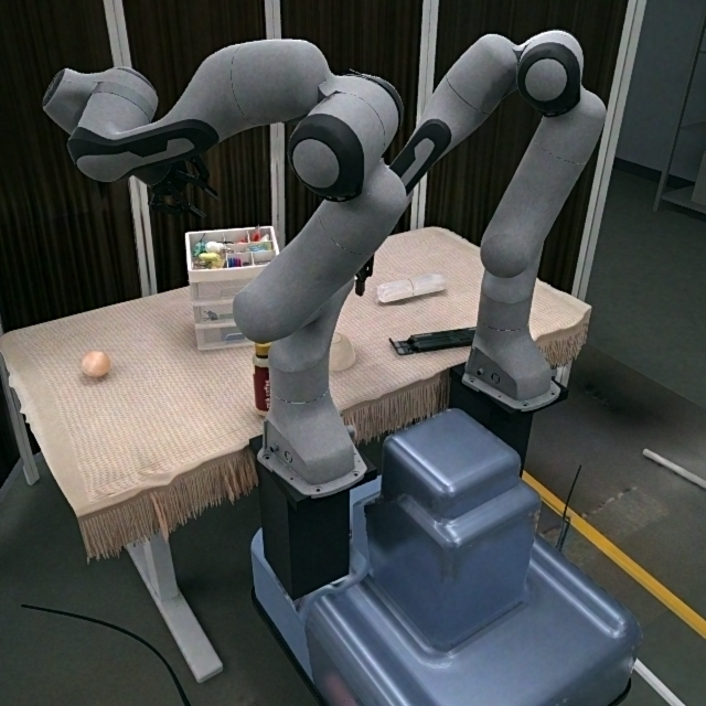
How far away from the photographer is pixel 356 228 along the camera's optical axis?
1.022m

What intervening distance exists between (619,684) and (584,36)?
175.2 centimetres

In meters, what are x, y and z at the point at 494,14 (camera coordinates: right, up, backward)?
(0.408, 0.973, -2.054)

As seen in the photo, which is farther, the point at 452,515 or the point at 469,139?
the point at 469,139

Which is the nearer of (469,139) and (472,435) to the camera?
(472,435)

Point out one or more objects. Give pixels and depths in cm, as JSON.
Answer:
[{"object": "light orange ball", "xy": [91, 365], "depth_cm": 158.9}, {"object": "black folded laptop stand", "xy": [426, 345], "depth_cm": 171.7}, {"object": "tablecloth", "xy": [160, 364], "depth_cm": 167.3}]

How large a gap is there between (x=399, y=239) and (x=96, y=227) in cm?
93.7

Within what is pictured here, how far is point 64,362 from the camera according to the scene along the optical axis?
1.678 metres

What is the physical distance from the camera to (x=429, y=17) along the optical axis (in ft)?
6.687

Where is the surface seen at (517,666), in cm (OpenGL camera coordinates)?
(32.6, -62.1, -141.3)

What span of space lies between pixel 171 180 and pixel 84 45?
2.914 feet

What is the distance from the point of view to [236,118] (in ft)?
3.260

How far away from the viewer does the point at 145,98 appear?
110.5 centimetres

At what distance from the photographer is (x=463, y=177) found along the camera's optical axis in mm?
2328

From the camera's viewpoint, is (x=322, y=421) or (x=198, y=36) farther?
(x=198, y=36)

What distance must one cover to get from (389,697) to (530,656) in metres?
0.303

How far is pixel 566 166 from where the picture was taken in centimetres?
129.5

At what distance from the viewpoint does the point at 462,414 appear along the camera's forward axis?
4.830 ft
